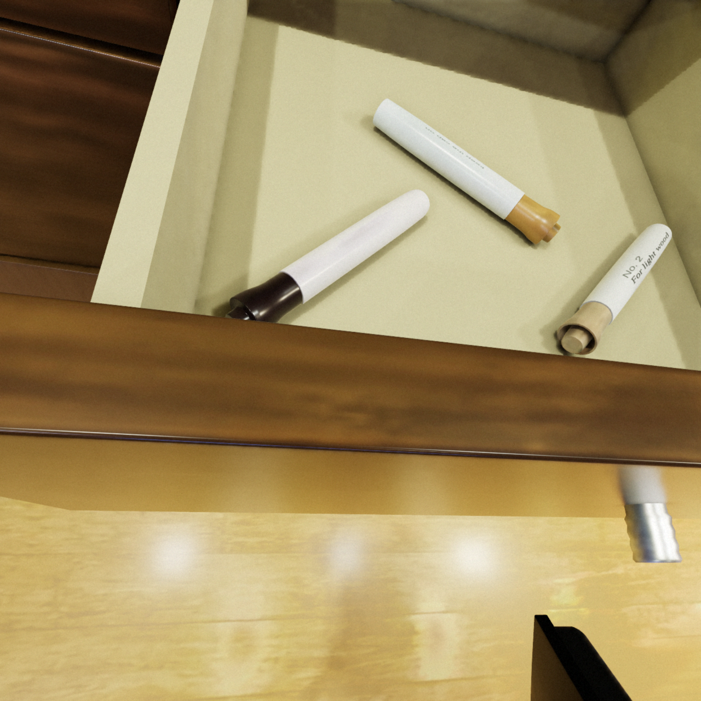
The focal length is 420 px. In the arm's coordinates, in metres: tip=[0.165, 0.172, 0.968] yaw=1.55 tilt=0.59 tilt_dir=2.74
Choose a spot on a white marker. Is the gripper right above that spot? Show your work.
White marker: at (427, 147)
Going straight down, the gripper lands at: (239, 547)
Error right in the image ≈ 0.072 m
Error up in the image ≈ 0.210 m
Image right, in the arm's axes = (cos(yaw), sin(yaw)) = (cos(1.55), sin(1.55)) = (0.021, 1.000)
Image up, in the arm's axes = (-sin(yaw), cos(yaw)) = (-1.000, 0.021)
Move = error right × image right + error up × image up = 0.072 × (0.021, 1.000) + 0.210 × (-1.000, 0.021) = (-0.208, 0.076) m
New position = tip + move = (0.165, 0.172) + (-0.208, 0.076) = (-0.043, 0.248) m
Distance to move = √((-0.208)² + 0.076²) = 0.221 m
Lined up (within 0.02 m)? 0.221 ≥ 0.02, so no
